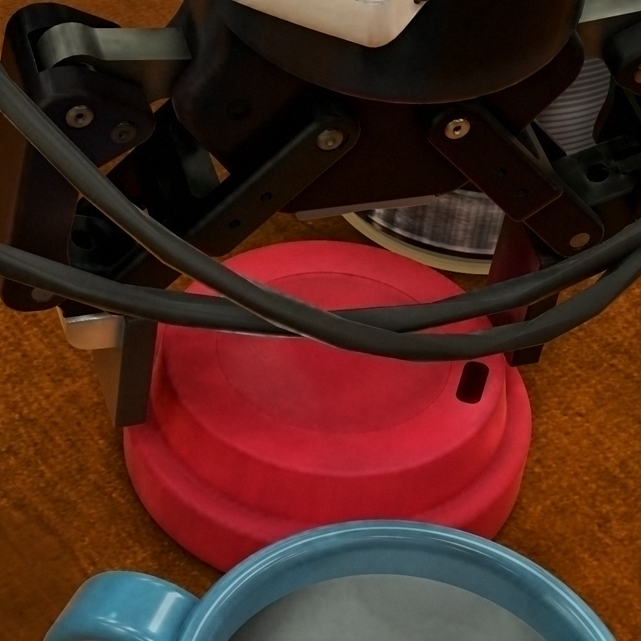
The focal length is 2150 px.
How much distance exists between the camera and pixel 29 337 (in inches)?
20.92

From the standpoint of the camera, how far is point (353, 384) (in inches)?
19.15

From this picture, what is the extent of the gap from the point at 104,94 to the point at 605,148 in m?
0.13

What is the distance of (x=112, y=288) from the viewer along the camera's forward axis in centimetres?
31.9

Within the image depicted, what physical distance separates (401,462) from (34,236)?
0.10m

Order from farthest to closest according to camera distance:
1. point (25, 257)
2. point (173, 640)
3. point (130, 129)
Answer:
point (130, 129), point (173, 640), point (25, 257)

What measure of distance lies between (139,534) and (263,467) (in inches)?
1.58

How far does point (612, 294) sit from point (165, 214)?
0.12 meters

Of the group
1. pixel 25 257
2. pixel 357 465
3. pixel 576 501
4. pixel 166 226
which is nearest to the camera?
pixel 25 257

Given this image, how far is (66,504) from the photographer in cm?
49.1

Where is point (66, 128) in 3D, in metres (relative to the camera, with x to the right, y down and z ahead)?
(-0.047, -0.035, 0.396)

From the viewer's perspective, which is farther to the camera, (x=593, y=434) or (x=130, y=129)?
(x=593, y=434)

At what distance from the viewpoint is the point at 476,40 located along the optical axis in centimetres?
37.4

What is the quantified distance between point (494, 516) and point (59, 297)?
0.12 meters

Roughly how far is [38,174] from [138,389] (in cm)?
7.5

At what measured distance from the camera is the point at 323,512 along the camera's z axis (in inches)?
18.33

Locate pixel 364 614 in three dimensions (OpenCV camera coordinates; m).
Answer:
(0.008, 0.054, 0.395)

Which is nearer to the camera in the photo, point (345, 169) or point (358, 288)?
point (345, 169)

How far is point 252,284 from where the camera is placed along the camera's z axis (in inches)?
12.00

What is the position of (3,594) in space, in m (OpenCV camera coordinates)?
(-0.069, 0.060, 0.471)

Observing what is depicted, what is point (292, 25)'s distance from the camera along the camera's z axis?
376 mm

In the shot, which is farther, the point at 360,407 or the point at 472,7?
the point at 360,407

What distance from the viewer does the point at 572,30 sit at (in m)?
0.40
